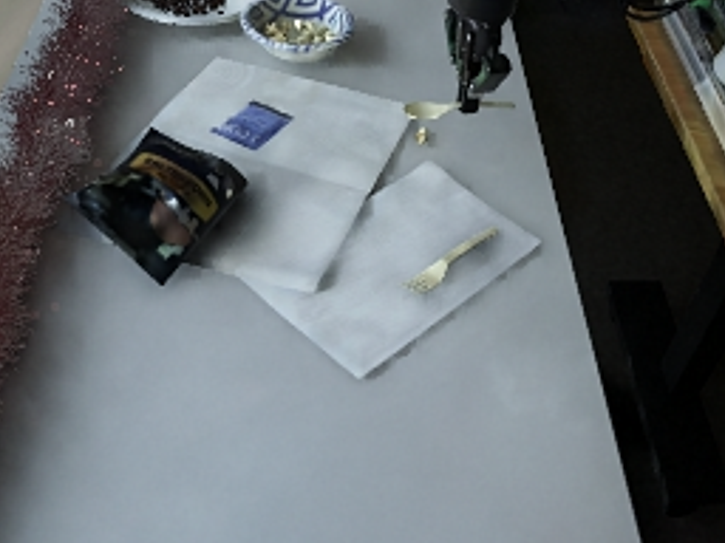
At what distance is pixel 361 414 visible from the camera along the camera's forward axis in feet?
2.257

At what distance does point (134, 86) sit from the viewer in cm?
103.7

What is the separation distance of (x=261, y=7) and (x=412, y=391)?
2.142 feet

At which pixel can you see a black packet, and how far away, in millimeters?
[162, 210], 794 millimeters

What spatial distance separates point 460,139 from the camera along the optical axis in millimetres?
976

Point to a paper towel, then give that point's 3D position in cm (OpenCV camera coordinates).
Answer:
(335, 154), at (-2.7, -13.8, 94.4)

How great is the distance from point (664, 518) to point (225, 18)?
1.233 metres

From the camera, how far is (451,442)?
0.664 metres

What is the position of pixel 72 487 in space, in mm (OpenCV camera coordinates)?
(-234, 180, 644)

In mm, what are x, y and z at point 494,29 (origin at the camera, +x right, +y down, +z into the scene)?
(143, -254, 820)

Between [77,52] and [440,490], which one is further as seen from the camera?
[77,52]

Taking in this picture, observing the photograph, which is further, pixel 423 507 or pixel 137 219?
pixel 137 219

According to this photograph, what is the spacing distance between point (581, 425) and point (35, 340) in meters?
0.516

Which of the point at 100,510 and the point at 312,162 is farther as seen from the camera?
the point at 312,162

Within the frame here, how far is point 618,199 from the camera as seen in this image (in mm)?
2177

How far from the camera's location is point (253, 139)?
955 mm

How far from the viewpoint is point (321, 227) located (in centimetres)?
85.6

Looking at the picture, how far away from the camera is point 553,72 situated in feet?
8.654

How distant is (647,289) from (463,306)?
1.137 metres
